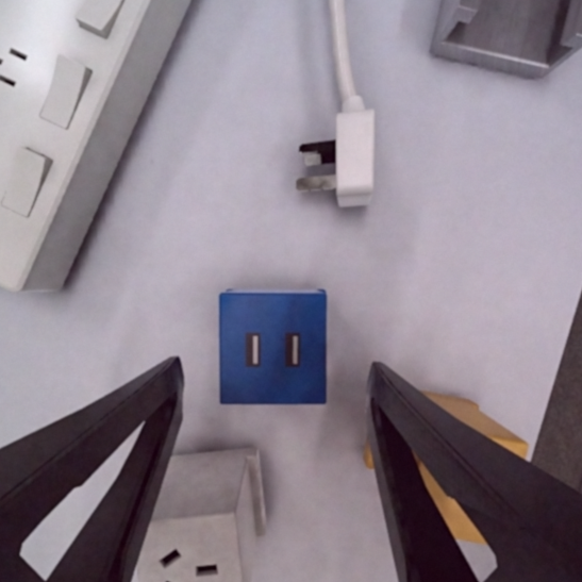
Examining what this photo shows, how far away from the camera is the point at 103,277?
15.0cm

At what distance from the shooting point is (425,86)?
0.150 metres

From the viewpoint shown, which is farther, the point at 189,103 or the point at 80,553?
the point at 189,103

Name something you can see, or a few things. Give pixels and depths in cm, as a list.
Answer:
- white power cord [339,22]: 12.3 cm
- blue block [278,341]: 10.8 cm
- white plug [359,136]: 11.3 cm

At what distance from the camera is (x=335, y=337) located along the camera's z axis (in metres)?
0.155

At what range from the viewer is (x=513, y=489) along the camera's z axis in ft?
0.143

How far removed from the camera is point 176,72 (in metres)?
0.146

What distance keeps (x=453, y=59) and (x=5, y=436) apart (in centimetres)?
33.2

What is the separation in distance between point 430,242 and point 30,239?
7.96 inches

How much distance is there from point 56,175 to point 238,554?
184mm

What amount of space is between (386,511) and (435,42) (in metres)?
0.208

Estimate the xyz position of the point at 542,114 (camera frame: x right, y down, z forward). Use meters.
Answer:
(0.139, -0.099, 0.152)

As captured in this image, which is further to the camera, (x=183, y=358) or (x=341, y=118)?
(x=183, y=358)

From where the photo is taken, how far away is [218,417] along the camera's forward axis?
0.511ft

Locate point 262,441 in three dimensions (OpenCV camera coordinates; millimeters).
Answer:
(-17, 87, 157)

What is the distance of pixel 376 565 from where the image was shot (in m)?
0.162

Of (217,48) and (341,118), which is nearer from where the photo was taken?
(341,118)

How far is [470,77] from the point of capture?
0.150m
